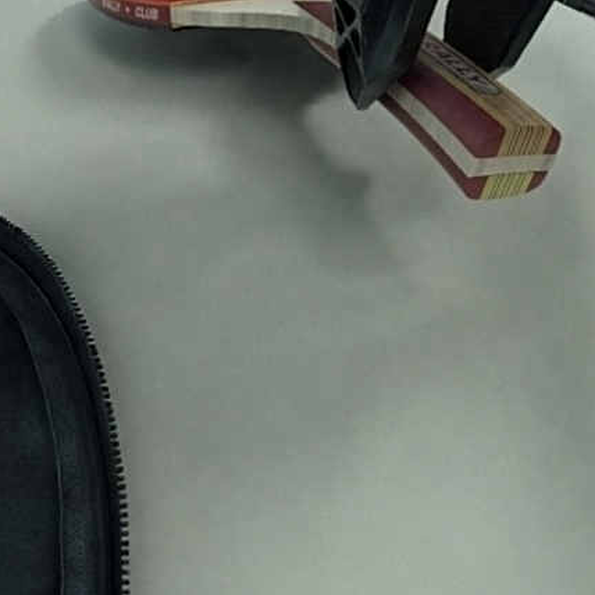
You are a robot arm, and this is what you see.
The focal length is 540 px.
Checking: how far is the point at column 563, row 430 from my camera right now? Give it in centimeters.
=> About 13.0 centimetres from the camera.
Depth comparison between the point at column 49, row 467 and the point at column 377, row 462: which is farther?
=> My answer is the point at column 377, row 462.
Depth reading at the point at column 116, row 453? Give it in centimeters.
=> It's 8.7 centimetres away.
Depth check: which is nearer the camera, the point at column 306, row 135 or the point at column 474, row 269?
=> The point at column 474, row 269 is closer to the camera.
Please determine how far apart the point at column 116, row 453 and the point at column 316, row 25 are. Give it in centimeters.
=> They're about 14.6 centimetres apart.
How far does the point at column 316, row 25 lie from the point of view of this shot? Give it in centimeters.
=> Its depth is about 16.5 centimetres.
